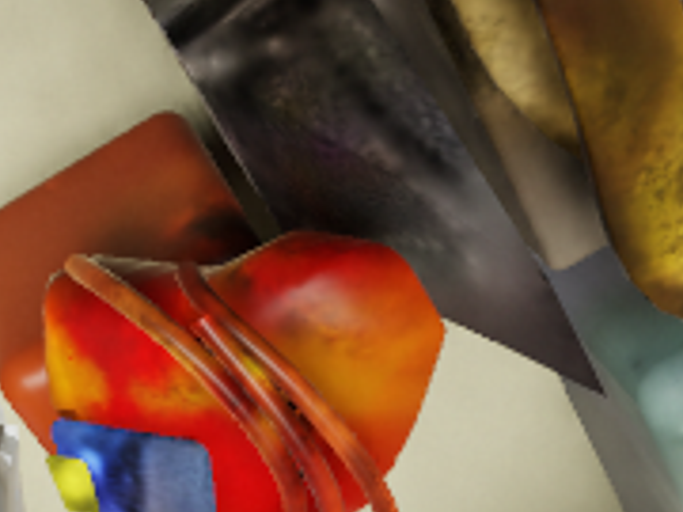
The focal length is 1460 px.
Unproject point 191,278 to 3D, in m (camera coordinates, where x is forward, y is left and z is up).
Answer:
(0.315, 0.032, -0.005)

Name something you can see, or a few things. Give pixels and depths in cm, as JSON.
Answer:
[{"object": "dark angular block", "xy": [229, 1], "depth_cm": 34.2}]

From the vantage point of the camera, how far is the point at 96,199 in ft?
1.259

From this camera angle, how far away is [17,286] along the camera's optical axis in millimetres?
368

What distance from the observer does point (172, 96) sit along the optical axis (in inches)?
16.25

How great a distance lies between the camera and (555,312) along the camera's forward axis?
32.5 centimetres

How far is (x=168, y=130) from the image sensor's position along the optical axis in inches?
15.58

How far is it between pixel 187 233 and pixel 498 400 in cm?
18.8

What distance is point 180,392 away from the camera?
0.322 metres

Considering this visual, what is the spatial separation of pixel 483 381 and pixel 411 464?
0.039 metres

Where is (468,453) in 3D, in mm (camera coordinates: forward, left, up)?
(514, -44, -69)

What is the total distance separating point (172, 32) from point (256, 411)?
9.4 centimetres

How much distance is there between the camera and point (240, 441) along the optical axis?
327 millimetres

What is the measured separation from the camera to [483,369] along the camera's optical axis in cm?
49.8
